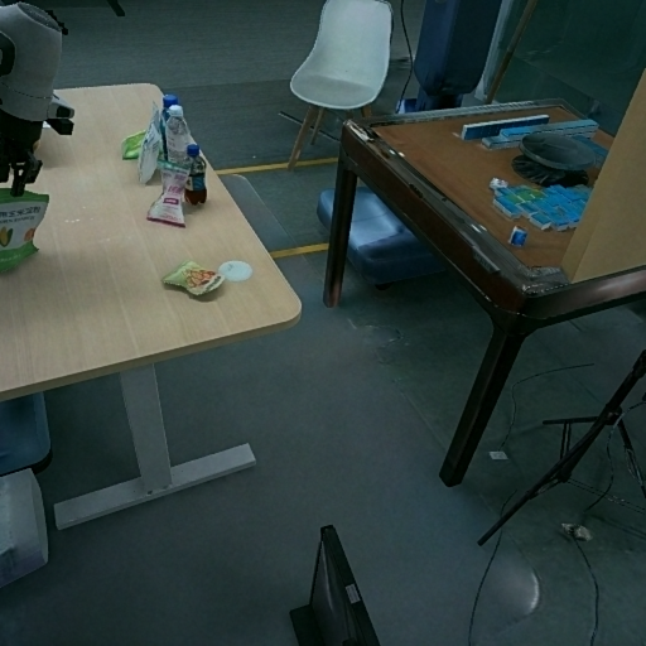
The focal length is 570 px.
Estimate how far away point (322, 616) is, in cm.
138.0
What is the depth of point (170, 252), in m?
1.341
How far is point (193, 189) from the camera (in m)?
1.465
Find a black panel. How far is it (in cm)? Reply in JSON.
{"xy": [328, 608], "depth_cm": 130.4}
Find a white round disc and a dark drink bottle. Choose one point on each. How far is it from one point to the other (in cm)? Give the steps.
White round disc: pixel (242, 274), depth ≈ 130.0 cm
Dark drink bottle: pixel (191, 189), depth ≈ 146.5 cm
Difference in the image plane ≈ 27.8 cm
Depth difference = 146.5 - 130.0 = 16.5 cm
Total distance = √(difference in the image plane² + depth difference²) = √(27.8² + 16.5²) = 32.3 cm
